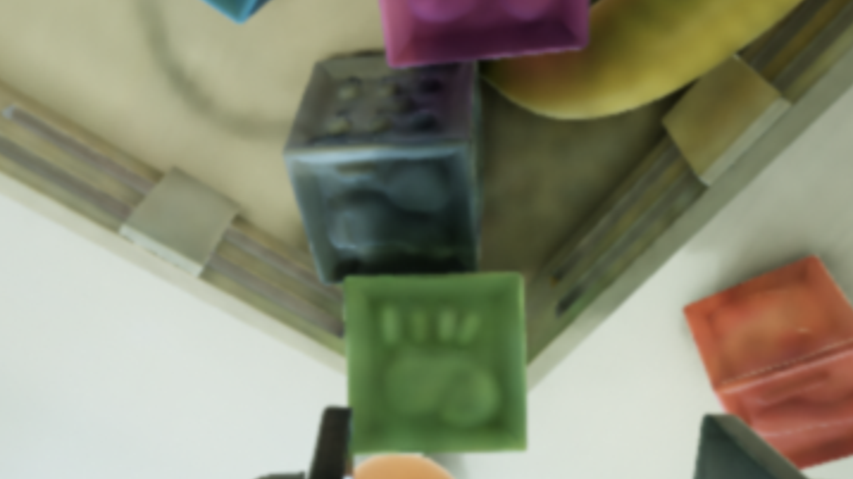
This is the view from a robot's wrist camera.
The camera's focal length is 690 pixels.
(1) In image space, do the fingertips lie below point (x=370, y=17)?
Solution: Yes
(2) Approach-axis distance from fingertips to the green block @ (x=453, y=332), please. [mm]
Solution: 39 millimeters
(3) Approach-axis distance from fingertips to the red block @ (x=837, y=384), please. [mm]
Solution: 72 millimeters
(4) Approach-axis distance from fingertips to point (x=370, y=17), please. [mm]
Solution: 95 millimeters
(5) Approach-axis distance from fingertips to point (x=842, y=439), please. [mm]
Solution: 79 millimeters
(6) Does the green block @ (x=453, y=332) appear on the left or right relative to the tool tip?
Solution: Left
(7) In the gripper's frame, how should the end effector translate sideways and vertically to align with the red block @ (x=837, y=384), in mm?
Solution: Right by 129 millimeters, down by 17 millimeters
